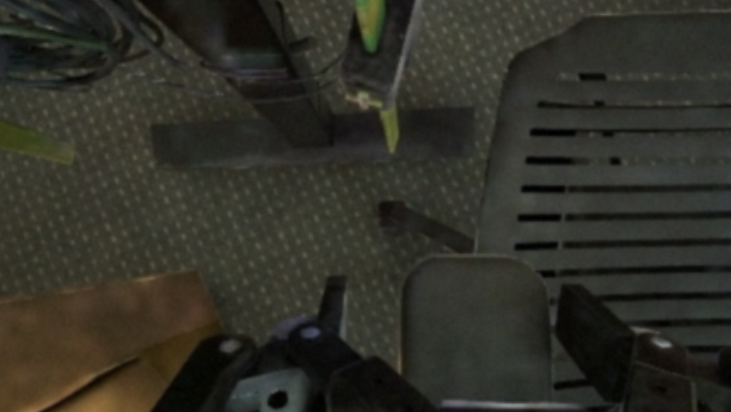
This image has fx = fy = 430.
Which would the camera see as farther away: the spot at pixel (92, 121) or the black chair at (503, 343)? Tell me briefly.
=> The spot at pixel (92, 121) is farther.
Which is farther out, the spot at pixel (370, 303) or the spot at pixel (106, 377)? Tell me briefly.
=> Looks like the spot at pixel (370, 303).
From the camera, how far is the spot at pixel (253, 373) in meters? No need to be exact. Tell me briefly.
=> That's 0.10 m.
Need depth of the spot at pixel (341, 382) from the camera. (Unit: meters) No need to be exact. Tell me briefly.
=> That's 0.09 m.
Work out how far the spot at pixel (384, 399) is from the black chair at (503, 343). (Unit: meters) No need to be exact. Tell me briefly.
=> I get 0.07 m.
camera to the spot at pixel (384, 399) distance pls
(Unit: meters) No need to be exact. Tell me briefly.
=> I'd say 0.08 m.
I'm wondering how far the spot at pixel (341, 382) is from the spot at pixel (370, 303). (Unit: meters) No need to be exact. Tell me briefly.
=> Approximately 0.77 m.
Estimate how far from the lens the spot at pixel (316, 145) is. (Unit: meters) No need to be exact. Tell me briefly.
=> Looks like 0.76 m.
